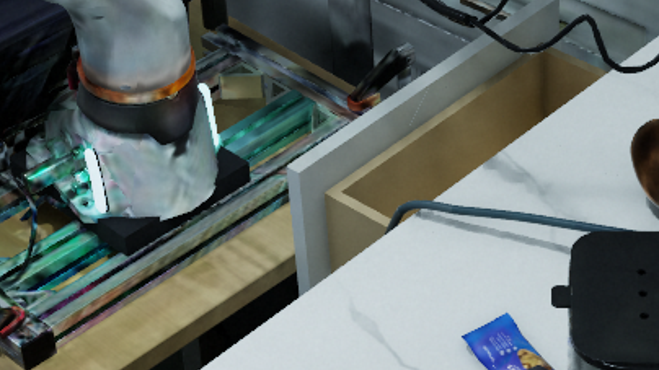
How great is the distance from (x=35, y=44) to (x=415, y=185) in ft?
1.409

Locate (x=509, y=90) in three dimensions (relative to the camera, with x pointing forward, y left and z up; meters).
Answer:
(2.087, -0.200, 0.105)

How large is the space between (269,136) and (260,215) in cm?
11.6

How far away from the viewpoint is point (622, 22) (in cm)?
218.5

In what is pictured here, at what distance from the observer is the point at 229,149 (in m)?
2.079

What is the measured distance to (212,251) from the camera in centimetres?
199.8

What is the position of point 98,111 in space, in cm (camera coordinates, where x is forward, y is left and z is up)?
(190.1, 23.2, 7.4)

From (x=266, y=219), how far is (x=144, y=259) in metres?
0.159

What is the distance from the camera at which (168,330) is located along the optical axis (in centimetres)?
190.7

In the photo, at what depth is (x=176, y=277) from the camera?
1968 millimetres

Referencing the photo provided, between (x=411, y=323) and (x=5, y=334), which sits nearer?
(x=411, y=323)

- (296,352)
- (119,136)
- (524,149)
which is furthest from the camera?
(119,136)

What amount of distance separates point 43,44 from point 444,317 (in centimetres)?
61.7

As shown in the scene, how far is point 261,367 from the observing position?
1579 mm

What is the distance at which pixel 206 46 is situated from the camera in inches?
88.75

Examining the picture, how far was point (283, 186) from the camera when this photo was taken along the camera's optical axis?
203.7 cm

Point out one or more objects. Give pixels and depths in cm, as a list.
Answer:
- dark cable (519, 215): 165.9 cm

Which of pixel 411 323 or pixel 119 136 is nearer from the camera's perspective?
pixel 411 323
